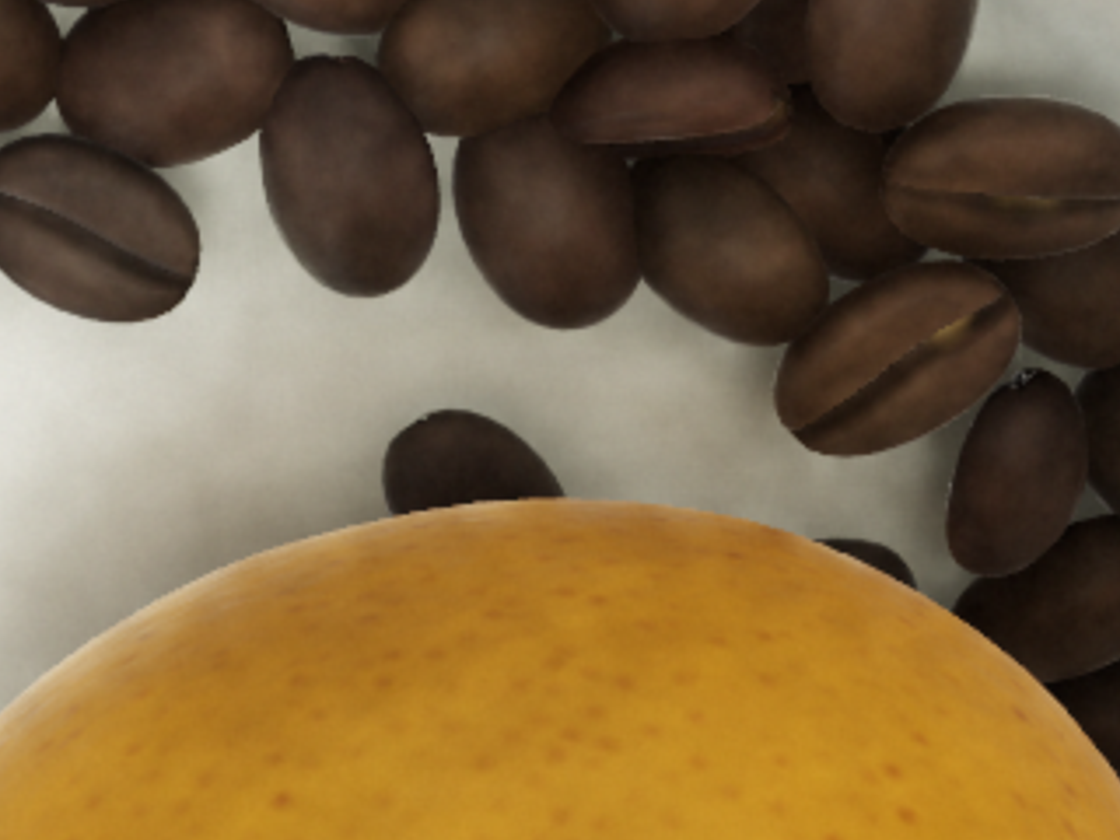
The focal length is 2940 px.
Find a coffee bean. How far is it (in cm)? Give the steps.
Position in the image: (544, 201)
Endpoints: (531, 115), (561, 332)
Apparent span = sqrt((561 - 531)**2 + (332 - 115)**2) = 219 px
Real span ~ 1.0 cm
Distance from the camera = focal length * real span / apparent span = 2940 * 1.0 / 219 = 13.4 cm
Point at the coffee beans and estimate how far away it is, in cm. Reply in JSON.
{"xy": [803, 22], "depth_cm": 12.8}
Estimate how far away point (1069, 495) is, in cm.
13.9
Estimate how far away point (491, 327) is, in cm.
14.0
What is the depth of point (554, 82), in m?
0.130
